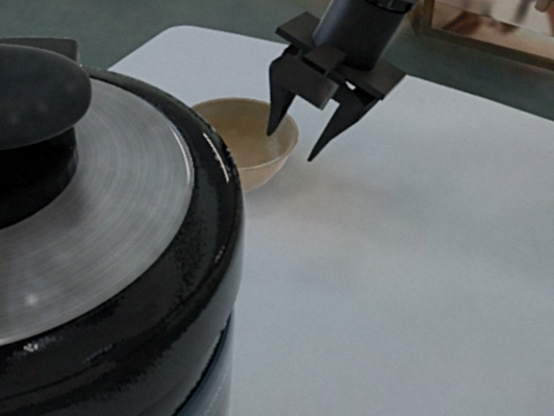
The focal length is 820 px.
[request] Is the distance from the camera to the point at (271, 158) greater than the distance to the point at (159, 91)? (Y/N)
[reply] Y
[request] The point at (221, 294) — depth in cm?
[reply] About 34.1 cm
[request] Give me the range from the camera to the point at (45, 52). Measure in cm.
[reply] About 33.6 cm
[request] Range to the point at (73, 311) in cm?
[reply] About 30.2 cm
